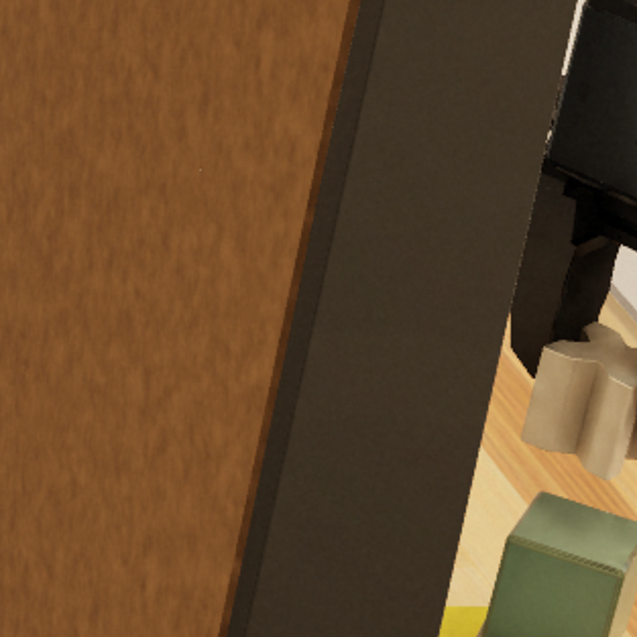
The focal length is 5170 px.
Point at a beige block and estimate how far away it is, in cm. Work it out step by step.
Location: (603, 432)
Endpoints: (575, 453), (626, 346)
Span in the image = sqrt((626 - 575)**2 + (453 - 346)**2) = 119 px
Actual span ~ 2.7 cm
Depth = focal length * actual span / span in the image = 5170 * 2.7 / 119 = 117.3 cm
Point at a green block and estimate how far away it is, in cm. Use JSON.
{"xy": [564, 605], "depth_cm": 118.9}
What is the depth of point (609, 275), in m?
1.198
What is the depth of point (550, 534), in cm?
119.3
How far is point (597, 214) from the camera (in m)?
1.182
